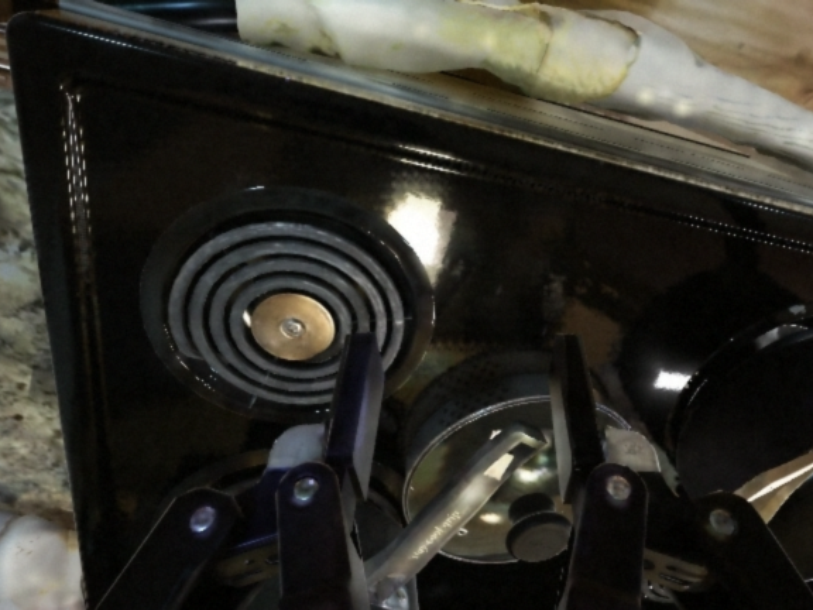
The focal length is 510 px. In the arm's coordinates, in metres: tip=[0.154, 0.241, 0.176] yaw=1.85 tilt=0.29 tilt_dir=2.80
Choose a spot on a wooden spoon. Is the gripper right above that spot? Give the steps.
Wooden spoon: at (795, 468)
Spot straight below the gripper: (413, 160)
Gap right in the picture ≈ 0.206 m
Gap up in the picture ≈ -0.156 m
Picture right, in the arm's axes = (cos(yaw), sin(yaw)) = (cos(1.85), sin(1.85)) = (-0.276, 0.961)
Picture up, in the arm's axes = (-sin(yaw), cos(yaw)) = (-0.961, -0.276)
Move = gap right · picture right + gap up · picture up = 0.206 · (-0.276, 0.961) + (-0.156) · (-0.961, -0.276) = (0.093, 0.241) m
Goal = tip + move = (0.154, 0.241) + (0.093, 0.241) = (0.247, 0.482) m
Distance to move = √(0.093² + 0.241²) = 0.258 m
Lined up (within 0.02 m)? 0.258 ≥ 0.02, so no
